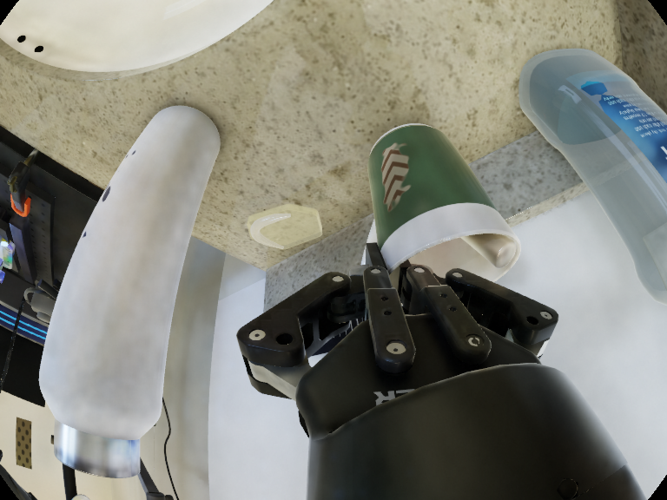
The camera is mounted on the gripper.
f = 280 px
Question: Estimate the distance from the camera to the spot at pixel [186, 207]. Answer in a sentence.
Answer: In camera coordinates, the spot at pixel [186, 207] has a depth of 15.8 centimeters.

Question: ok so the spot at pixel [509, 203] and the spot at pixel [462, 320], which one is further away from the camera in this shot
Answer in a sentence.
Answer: Between the spot at pixel [462, 320] and the spot at pixel [509, 203], the one that lies farther from the camera is the spot at pixel [509, 203].

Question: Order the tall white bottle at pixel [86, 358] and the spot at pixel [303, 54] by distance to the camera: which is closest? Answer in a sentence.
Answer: Looking at the tall white bottle at pixel [86, 358] and the spot at pixel [303, 54], what sits nearer the lens is the tall white bottle at pixel [86, 358].

